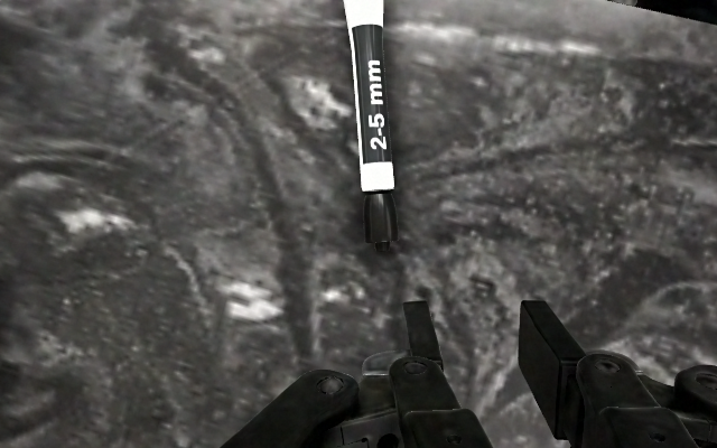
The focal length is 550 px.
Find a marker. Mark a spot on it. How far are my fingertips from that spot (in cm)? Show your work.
Where the fingertips would meet: at (471, 329), depth ≈ 16.5 cm
Marker: at (372, 64), depth ≈ 25.1 cm
Forward = object depth - fingertip depth = 25.1 - 16.5 = 8.6 cm
Right of the fingertips ≈ -2.8 cm
Down from the fingertips ≈ -10.4 cm
Straight-line distance = √(forward² + right² + down²) = √(8.6² + (-2.8)² + (-10.4)²) = 13.8 cm
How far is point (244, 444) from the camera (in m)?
0.095
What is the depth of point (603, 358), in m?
0.121
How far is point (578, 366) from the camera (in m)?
0.120
